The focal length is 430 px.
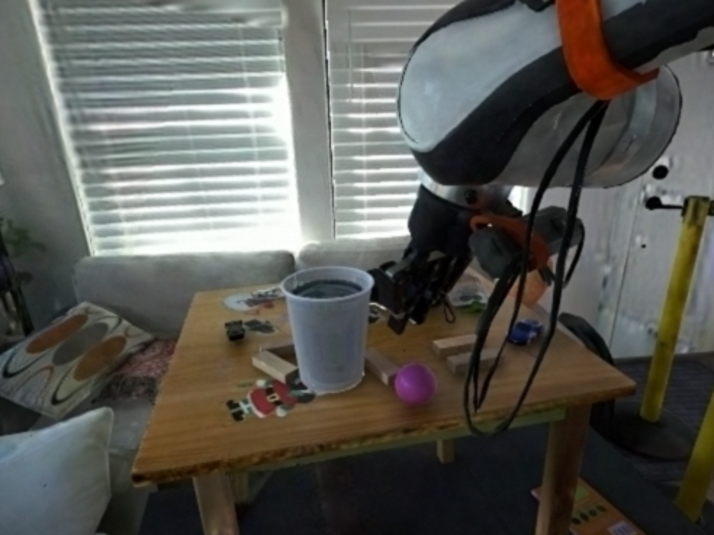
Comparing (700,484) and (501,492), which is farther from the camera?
(700,484)

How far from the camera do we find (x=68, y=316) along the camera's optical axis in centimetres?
154.1

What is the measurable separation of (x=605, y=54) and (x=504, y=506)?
3.562ft

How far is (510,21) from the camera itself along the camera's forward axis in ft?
0.648

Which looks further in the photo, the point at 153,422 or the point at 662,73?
the point at 153,422

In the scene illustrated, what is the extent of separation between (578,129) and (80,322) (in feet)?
5.651

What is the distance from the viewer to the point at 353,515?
995mm

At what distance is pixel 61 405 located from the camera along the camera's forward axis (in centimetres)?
128.7

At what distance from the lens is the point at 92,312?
1.599 meters

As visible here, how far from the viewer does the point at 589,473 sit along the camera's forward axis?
1087mm

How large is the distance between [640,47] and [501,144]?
0.232ft

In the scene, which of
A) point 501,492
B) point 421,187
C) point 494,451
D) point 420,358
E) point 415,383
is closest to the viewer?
point 421,187

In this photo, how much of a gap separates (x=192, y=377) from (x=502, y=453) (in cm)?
90.9

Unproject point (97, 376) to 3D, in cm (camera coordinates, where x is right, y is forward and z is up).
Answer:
(-85.4, 142.1, -36.0)

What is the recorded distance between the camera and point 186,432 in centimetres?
49.4

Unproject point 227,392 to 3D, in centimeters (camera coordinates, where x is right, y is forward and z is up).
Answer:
(-17.1, 56.6, -16.4)

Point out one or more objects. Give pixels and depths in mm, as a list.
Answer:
- white translucent plastic tub (333, 360): 533 mm
- pink toy ball (412, 379): 505 mm
- patterned cushion (64, 364): 1357 mm

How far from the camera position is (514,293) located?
1.477 metres
